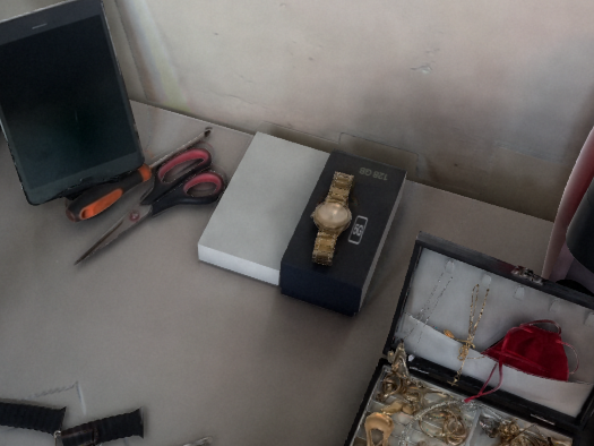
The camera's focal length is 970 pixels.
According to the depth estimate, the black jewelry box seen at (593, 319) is 86 centimetres from the camera.
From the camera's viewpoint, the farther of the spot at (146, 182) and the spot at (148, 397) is the spot at (146, 182).
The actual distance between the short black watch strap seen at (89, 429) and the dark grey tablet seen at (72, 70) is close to 37 centimetres.
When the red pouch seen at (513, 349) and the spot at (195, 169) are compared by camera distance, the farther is the spot at (195, 169).
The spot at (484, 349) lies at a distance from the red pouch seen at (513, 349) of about 3 centimetres.
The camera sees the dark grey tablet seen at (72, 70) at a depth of 102 centimetres.
